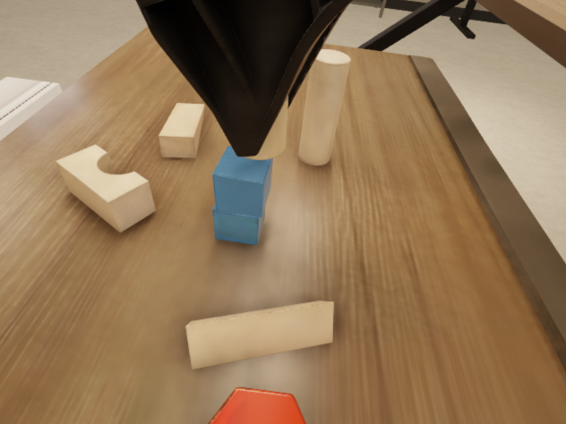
Between pixel (x=72, y=354) and the tall plain wooden cylinder located at (x=332, y=70), the one closer to the camera is pixel (x=72, y=354).
Seen from the camera, the plain wooden block located at (x=182, y=142) lies at a depth of 282 millimetres.
The distance from the camera to the plain wooden arch located at (x=124, y=192) is 214 millimetres.
Measured from the camera, the closer of the plain wooden triangular prism located at (x=255, y=336) and the blue cube located at (x=233, y=227) is the plain wooden triangular prism.
The camera sees pixel (x=397, y=263) at a depth of 227 millimetres.
